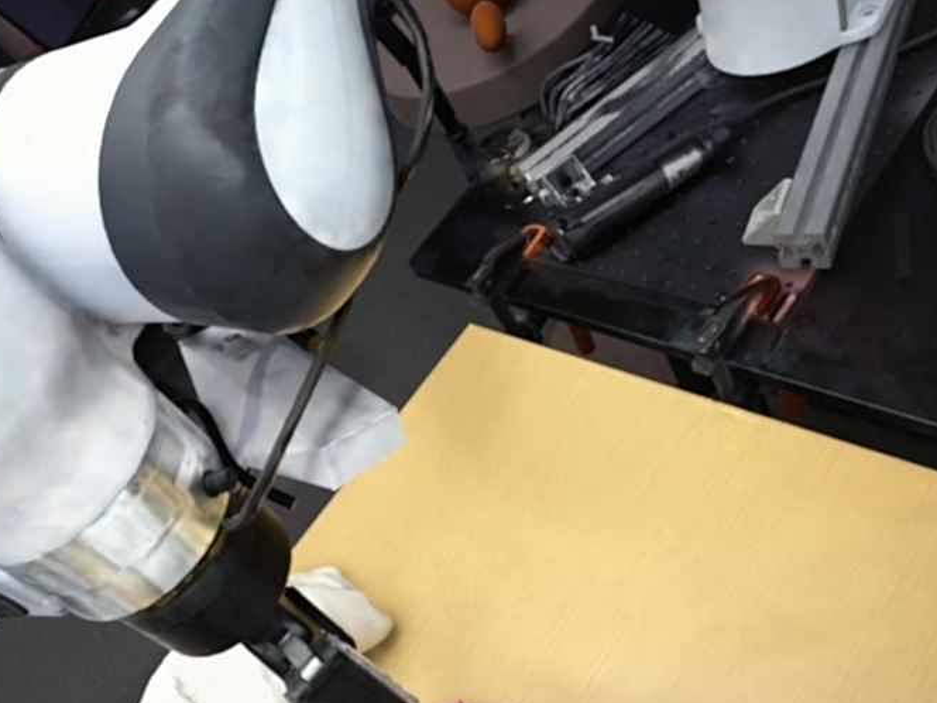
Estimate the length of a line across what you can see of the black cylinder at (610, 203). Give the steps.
Real size: about 17.2 cm
Opposite edges: (560, 243), (705, 129)
Size in pixels = sqrt((705 - 560)^2 + (243 - 129)^2) = 184 px
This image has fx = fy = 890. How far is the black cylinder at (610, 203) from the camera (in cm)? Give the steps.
Depth = focal length * real size / size in pixels = 890 * 17.2 / 184 = 83.2 cm
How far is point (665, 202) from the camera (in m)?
0.855
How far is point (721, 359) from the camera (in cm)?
72.2
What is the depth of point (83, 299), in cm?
30.3
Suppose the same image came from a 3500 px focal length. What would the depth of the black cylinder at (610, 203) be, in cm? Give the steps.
Depth = focal length * real size / size in pixels = 3500 * 17.2 / 184 = 327.2 cm
